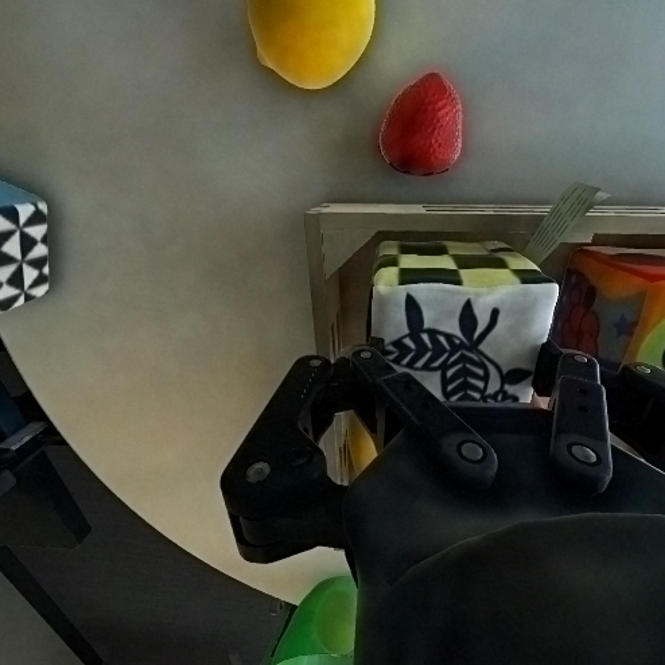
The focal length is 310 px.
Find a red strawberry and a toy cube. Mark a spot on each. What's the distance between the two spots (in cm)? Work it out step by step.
Red strawberry: pixel (432, 105), depth ≈ 15.1 cm
Toy cube: pixel (483, 341), depth ≈ 13.5 cm
Difference in the image plane ≈ 11.4 cm
Depth difference = 15.1 - 13.5 = 1.6 cm
Straight-line distance = √(difference in the image plane² + depth difference²) = √(11.4² + 1.6²) = 11.5 cm
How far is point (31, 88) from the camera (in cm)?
19.2
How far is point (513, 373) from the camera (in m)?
0.140
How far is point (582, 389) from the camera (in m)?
0.094
